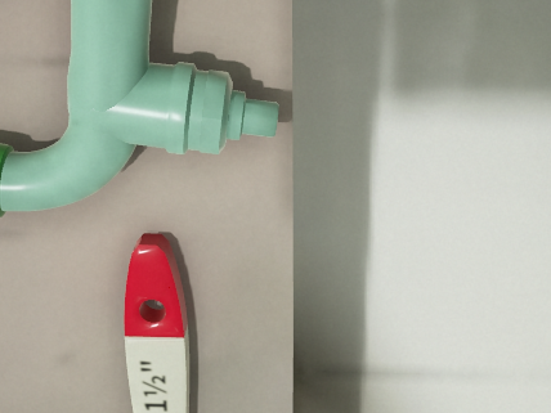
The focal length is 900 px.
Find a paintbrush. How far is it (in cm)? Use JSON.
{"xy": [165, 386], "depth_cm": 27.6}
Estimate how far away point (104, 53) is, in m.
0.218
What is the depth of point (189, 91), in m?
0.226
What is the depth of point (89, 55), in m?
0.219
